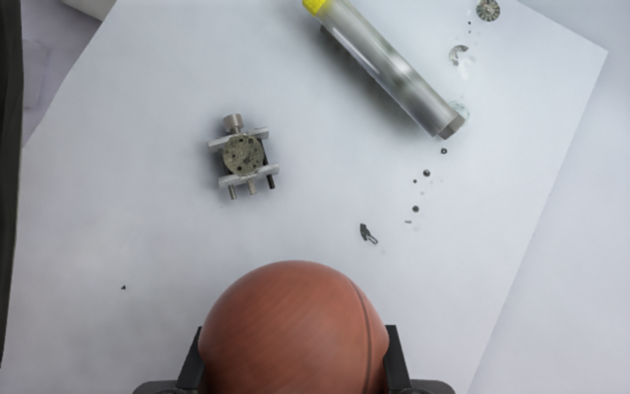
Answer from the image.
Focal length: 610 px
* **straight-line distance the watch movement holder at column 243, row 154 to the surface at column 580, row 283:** 16.1 centimetres
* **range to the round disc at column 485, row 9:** 28.8 centimetres
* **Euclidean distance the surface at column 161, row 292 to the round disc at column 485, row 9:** 19.5 centimetres
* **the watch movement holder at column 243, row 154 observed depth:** 25.0 centimetres
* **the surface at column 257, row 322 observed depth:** 17.3 centimetres
